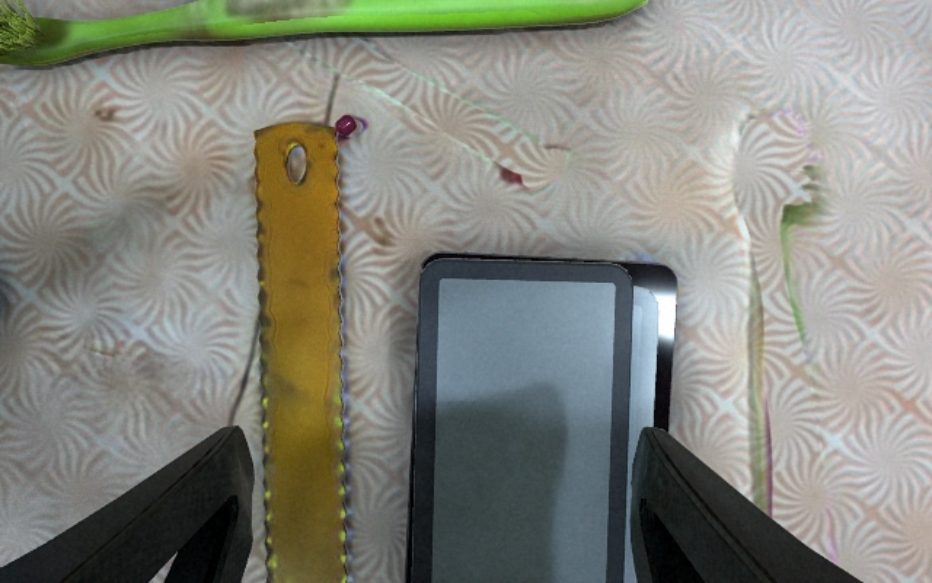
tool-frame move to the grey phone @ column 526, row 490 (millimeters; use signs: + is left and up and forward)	[-20, -32, +18]
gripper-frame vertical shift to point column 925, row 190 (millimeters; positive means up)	+24
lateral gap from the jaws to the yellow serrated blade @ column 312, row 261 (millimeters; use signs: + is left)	+39
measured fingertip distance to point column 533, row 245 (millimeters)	75
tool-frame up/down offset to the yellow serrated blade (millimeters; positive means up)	+7
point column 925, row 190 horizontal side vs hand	right
